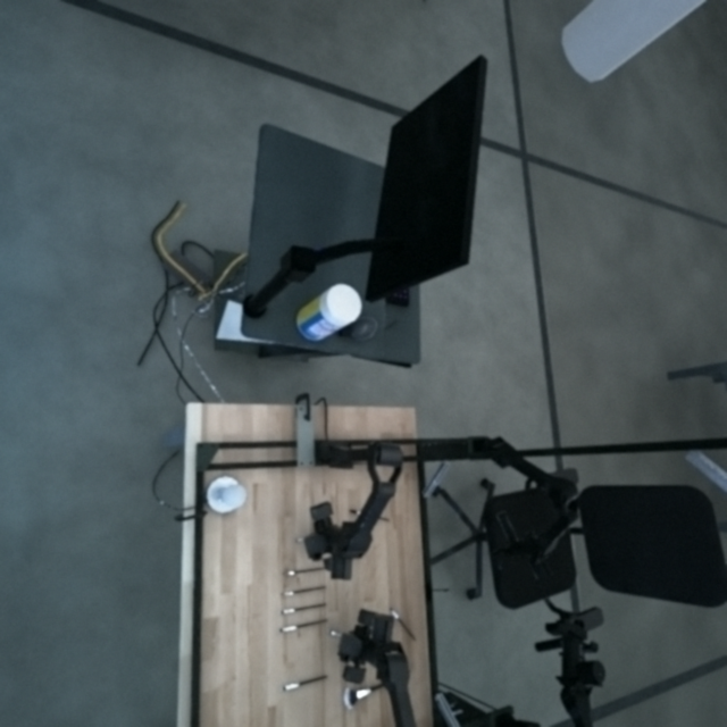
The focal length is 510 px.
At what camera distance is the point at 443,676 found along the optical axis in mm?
2504

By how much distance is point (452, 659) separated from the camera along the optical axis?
254.7 centimetres

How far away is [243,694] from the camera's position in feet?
4.50

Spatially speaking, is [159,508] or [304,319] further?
[159,508]

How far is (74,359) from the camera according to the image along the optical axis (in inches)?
78.46

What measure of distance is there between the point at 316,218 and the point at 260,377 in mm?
960

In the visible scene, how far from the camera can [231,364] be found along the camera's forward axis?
2.29 metres

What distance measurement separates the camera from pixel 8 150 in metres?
2.02

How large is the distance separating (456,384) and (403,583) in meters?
1.42

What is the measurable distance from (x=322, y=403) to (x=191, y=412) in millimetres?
1065

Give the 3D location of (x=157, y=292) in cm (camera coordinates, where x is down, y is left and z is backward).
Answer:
(-30.7, 89.1, -219.4)

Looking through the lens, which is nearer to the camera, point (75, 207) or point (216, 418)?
point (216, 418)

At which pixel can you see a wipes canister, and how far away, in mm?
(332,307), 1333 mm

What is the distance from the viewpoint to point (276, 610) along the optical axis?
1.45 meters

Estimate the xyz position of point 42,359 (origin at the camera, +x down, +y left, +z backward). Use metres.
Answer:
(-0.015, 1.227, -1.941)

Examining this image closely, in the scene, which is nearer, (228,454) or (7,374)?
(228,454)

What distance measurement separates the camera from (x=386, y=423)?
1.75 metres

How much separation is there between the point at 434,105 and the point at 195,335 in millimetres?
1382
